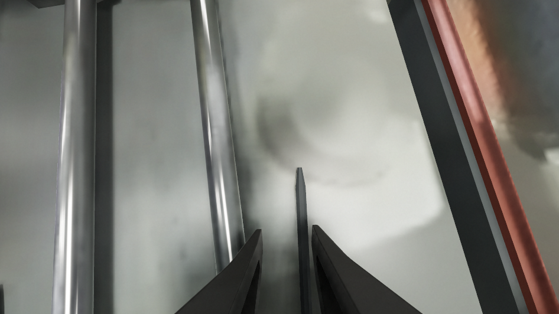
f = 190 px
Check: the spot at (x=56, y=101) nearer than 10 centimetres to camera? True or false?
False
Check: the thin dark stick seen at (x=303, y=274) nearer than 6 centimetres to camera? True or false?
False
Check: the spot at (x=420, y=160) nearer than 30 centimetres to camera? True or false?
True
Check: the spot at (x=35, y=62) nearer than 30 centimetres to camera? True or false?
True
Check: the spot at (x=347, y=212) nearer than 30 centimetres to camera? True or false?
True
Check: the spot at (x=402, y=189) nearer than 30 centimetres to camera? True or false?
True
